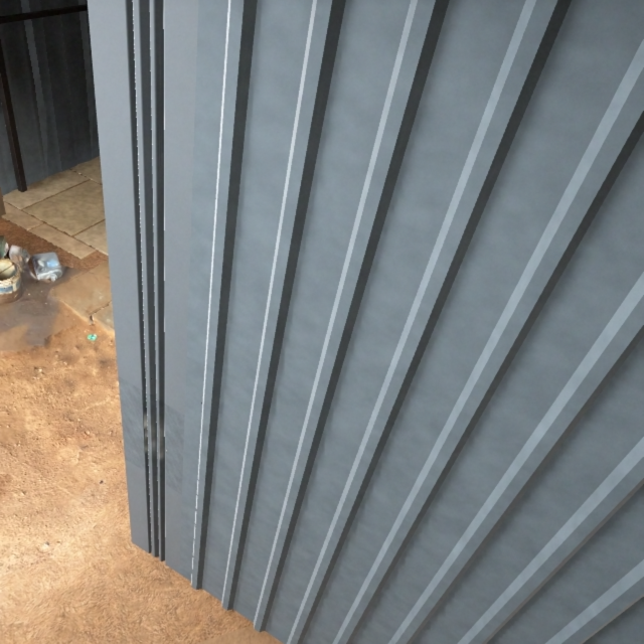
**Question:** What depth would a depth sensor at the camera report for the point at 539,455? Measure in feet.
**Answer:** 4.7

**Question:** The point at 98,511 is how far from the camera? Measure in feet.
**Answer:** 10.7

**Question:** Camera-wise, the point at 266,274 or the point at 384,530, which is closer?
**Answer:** point at 266,274

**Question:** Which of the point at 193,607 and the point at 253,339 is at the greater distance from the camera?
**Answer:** point at 193,607

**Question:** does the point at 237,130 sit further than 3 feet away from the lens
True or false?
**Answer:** True

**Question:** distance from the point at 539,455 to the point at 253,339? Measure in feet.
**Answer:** 2.9

